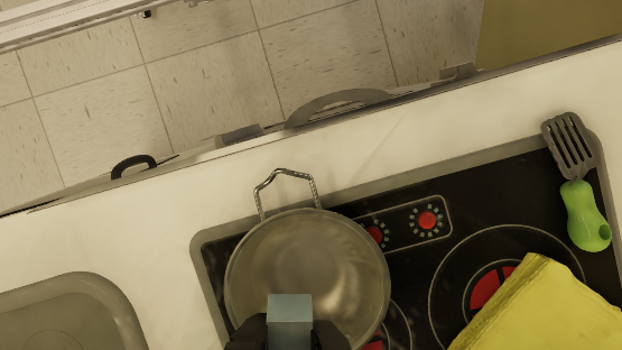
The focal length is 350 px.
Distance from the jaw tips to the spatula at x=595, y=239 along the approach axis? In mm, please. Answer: 20 mm.
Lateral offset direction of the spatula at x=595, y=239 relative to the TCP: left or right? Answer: Right.
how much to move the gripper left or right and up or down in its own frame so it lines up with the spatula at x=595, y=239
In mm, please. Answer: Right 185 mm, up 47 mm.
